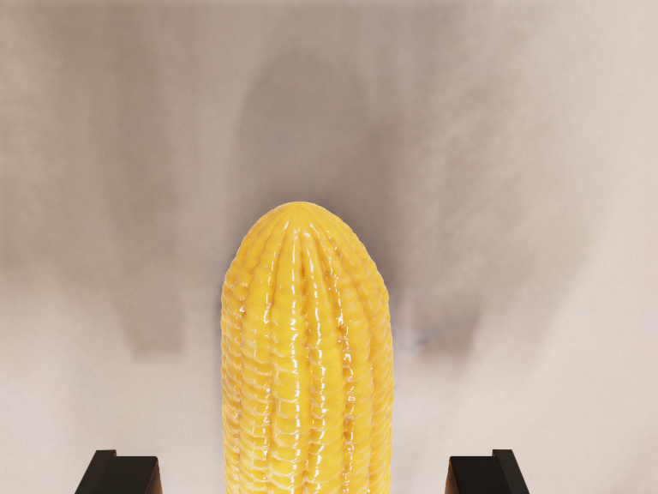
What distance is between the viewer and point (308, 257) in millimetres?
126

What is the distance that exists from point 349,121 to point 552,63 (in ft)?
0.15

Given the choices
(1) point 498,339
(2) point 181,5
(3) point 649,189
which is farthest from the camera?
(1) point 498,339

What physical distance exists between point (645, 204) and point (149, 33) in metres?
0.12

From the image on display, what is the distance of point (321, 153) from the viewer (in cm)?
14.9

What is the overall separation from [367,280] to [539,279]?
6.0 centimetres

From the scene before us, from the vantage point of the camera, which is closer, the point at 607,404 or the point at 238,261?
the point at 238,261

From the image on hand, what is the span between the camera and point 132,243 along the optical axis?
0.16 metres

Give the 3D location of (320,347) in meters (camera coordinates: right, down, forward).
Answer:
(-0.002, 0.021, 0.129)

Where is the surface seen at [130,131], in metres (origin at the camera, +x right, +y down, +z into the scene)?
(-0.046, -0.027, 0.146)

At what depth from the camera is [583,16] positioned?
0.13 meters

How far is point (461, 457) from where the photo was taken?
0.14 m

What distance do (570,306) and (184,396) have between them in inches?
4.58

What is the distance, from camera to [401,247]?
16.3cm

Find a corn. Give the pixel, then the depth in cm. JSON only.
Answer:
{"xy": [330, 299], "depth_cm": 12.8}

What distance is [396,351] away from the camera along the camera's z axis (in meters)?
0.18

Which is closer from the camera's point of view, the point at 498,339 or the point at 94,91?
the point at 94,91

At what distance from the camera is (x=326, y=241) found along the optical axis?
0.13 m
